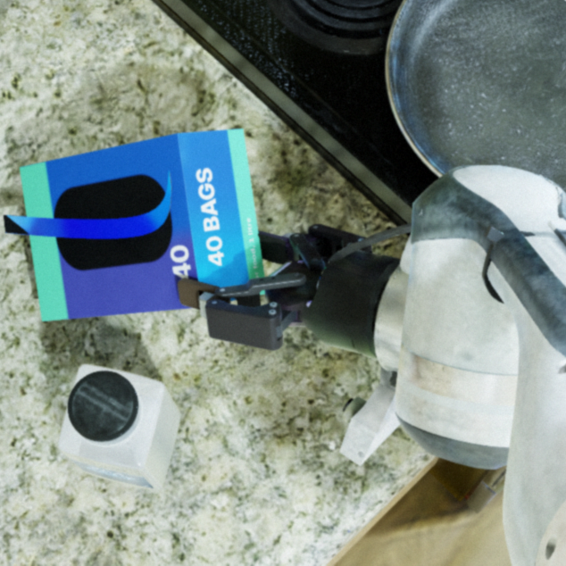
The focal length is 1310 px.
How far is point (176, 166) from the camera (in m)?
1.014
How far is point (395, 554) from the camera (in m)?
1.984
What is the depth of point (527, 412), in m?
0.616
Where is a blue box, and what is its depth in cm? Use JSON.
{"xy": [160, 188], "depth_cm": 102.7}
